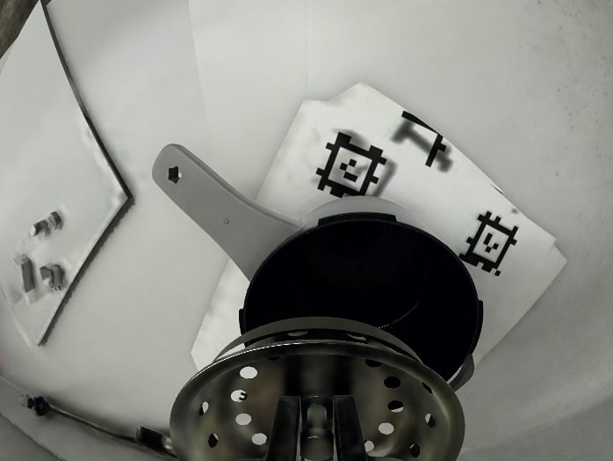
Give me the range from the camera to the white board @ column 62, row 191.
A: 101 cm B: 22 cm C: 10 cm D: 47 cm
B
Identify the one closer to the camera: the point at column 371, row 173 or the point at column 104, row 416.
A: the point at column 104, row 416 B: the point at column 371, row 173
B
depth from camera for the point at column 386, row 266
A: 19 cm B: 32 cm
A
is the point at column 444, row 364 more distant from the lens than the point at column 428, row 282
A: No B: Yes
A
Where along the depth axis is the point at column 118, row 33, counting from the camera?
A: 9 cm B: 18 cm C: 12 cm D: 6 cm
B
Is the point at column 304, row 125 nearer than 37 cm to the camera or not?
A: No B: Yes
B
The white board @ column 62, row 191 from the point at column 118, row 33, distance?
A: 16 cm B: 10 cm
A
